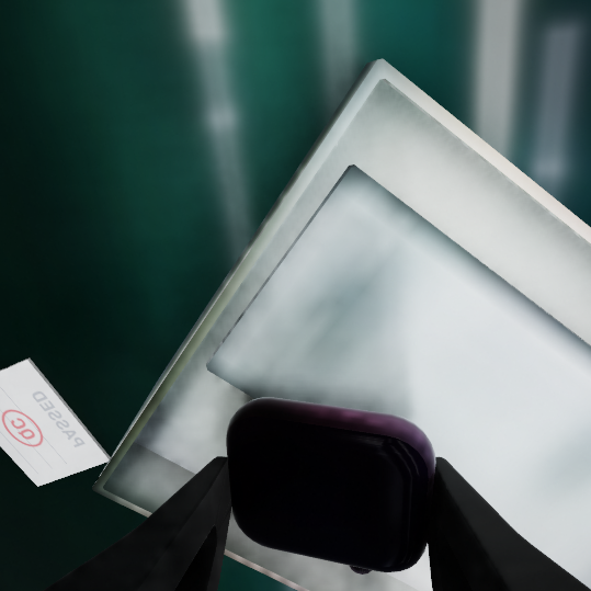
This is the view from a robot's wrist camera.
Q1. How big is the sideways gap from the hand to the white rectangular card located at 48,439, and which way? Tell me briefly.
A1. Should be 10cm left.

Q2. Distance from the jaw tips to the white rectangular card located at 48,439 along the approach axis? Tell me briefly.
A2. 5cm or so.

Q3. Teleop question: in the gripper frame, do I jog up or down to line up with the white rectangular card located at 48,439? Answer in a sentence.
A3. Go down.

